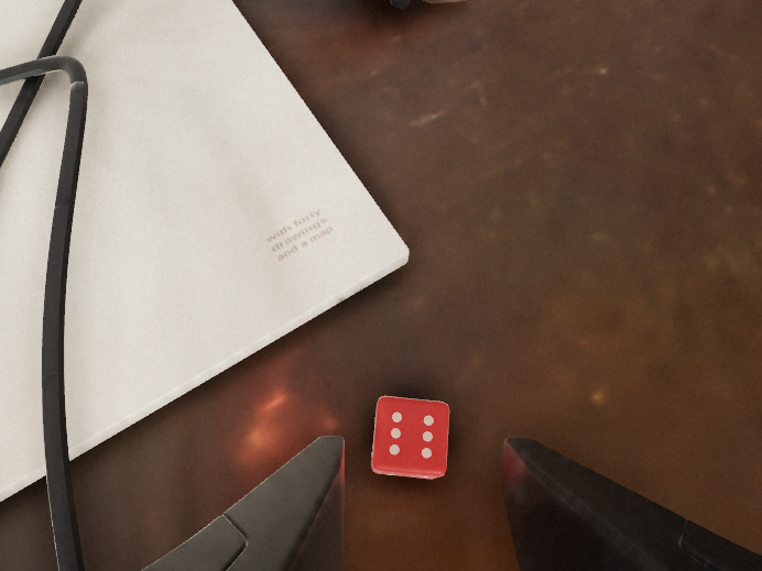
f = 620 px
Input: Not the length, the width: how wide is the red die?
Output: 1.4 cm
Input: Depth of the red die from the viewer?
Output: 11.6 cm
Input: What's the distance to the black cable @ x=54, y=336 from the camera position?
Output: 11.0 cm
